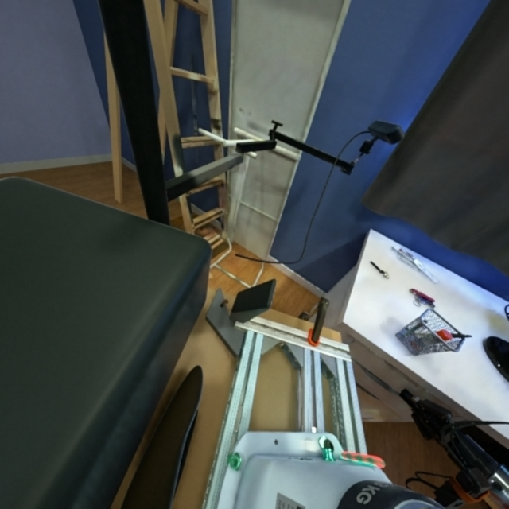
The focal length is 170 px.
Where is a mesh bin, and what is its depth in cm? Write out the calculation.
Location: (407, 343)
Opposite edges: (413, 355), (449, 322)
Span in the image = √((449 − 413)² + (355 − 322)²) = 49 px
Physical span ≈ 13.9 cm
Distance = focal length × physical span ÷ span in the image = 170 × 13.9 ÷ 49 = 48.2 cm
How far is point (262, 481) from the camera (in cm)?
18.6
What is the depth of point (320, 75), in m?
0.66
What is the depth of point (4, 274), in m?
0.18
